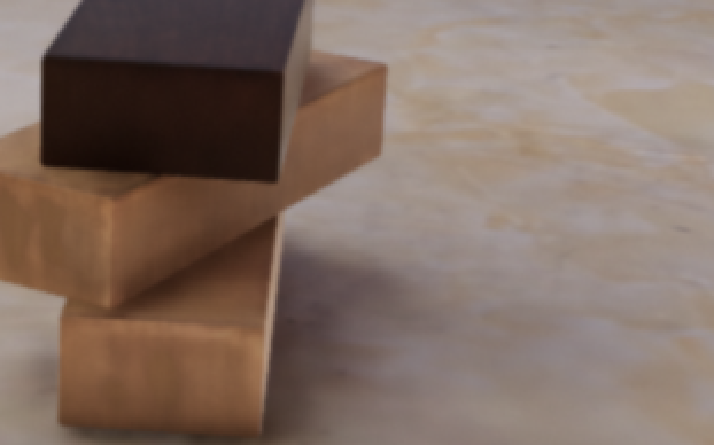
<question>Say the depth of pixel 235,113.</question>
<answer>263 millimetres.</answer>
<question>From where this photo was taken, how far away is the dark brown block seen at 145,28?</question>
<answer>276 millimetres.</answer>
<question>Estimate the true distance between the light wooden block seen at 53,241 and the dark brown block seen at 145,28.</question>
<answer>32 millimetres.</answer>
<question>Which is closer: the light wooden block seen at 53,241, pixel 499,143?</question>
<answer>The light wooden block seen at 53,241.</answer>
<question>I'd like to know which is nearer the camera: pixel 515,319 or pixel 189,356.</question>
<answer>Pixel 189,356.</answer>
